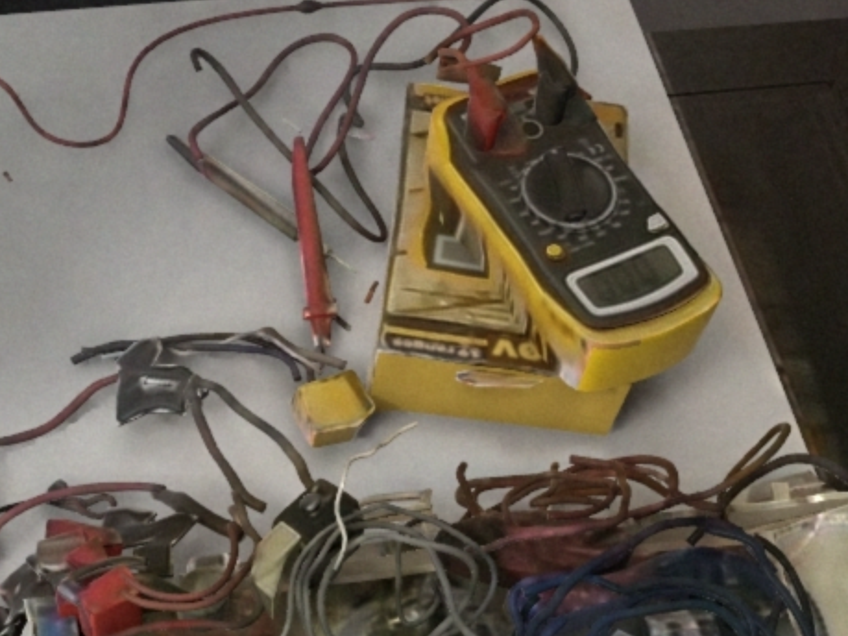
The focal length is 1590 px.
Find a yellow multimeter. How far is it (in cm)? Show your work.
Position in the image: (579, 241)
Endpoints: (475, 260), (622, 158)
Apparent size = √((622 - 475)² + (260 - 158)²) = 179 px
True size ≈ 7.7 cm
Depth = focal length × true size / apparent size = 1590 × 7.7 / 179 = 68.4 cm
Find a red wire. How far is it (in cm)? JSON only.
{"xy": [311, 4], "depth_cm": 83.6}
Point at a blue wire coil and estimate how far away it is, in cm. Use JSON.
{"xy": [728, 587], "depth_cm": 62.0}
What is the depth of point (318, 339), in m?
0.720
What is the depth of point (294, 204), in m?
0.736
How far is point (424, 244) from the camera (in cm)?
70.6
